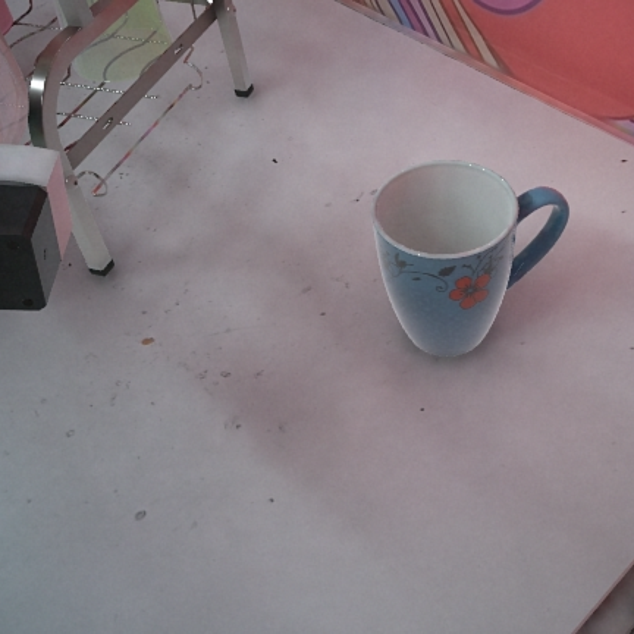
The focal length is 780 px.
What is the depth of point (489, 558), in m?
0.400
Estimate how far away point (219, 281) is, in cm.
53.9
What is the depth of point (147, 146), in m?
0.645
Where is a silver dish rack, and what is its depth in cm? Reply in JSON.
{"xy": [59, 50], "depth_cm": 45.9}
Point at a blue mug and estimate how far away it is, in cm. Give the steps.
Location: (432, 289)
Edges: (394, 311), (498, 174)
Span in pixels = sqrt((498 - 394)^2 + (311 - 174)^2) = 172 px
Actual span ≈ 9.8 cm
Depth = focal length * actual span / span in pixels = 780 * 9.8 / 172 = 44.4 cm
